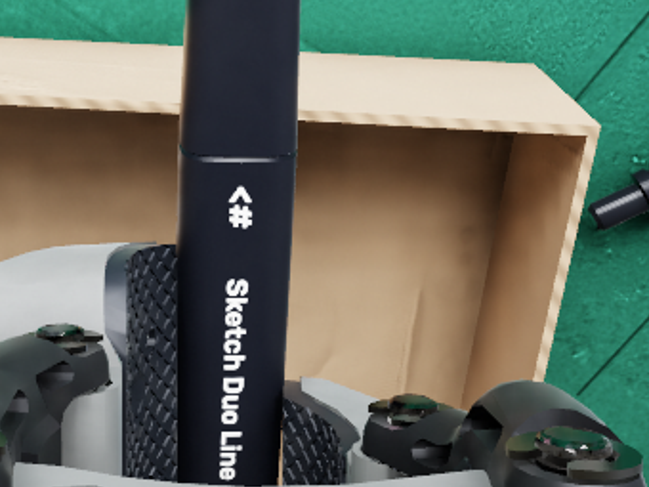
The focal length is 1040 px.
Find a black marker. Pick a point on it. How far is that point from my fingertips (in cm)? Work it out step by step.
Where the fingertips would meet: at (226, 431), depth ≈ 15.6 cm
Black marker: at (251, 111), depth ≈ 12.6 cm
Ahead = object depth − fingertip depth = 12.6 − 15.6 = -3.0 cm
Right of the fingertips ≈ 0.2 cm
Down from the fingertips ≈ -4.8 cm
Straight-line distance = √(ahead² + right² + down²) = √((-3.0)² + 0.2² + (-4.8)²) = 5.7 cm
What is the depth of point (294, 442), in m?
0.134
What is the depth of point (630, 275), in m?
0.244
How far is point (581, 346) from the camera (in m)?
0.250
